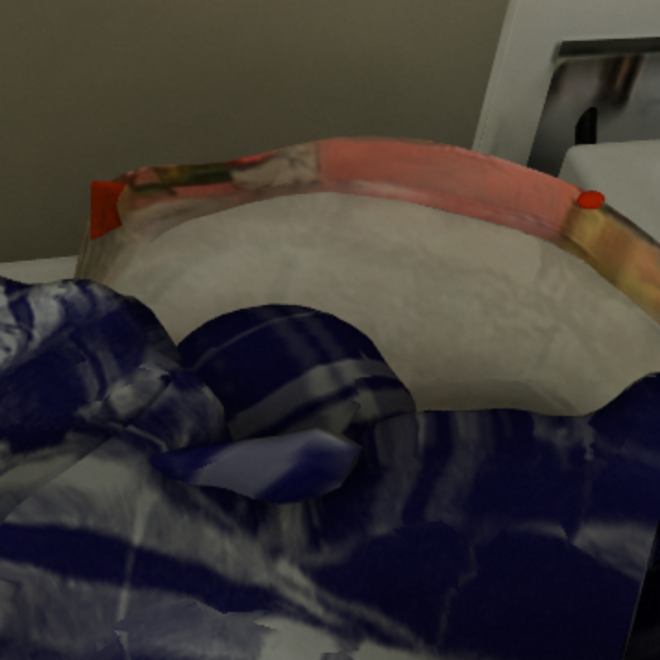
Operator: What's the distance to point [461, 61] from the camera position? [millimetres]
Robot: Point [461, 61] has a depth from the camera of 822 mm.
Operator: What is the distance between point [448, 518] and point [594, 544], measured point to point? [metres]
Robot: Going straight from point [448, 518] to point [594, 544] covers 0.023 m.
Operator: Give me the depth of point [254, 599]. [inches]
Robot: Point [254, 599] sits 6.5 in from the camera.
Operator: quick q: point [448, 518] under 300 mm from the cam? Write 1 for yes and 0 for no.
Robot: 1
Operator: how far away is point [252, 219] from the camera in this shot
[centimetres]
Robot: Relative to the camera, point [252, 219] sits at a depth of 44.3 cm.
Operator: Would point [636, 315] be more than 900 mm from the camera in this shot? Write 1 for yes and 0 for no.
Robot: 0
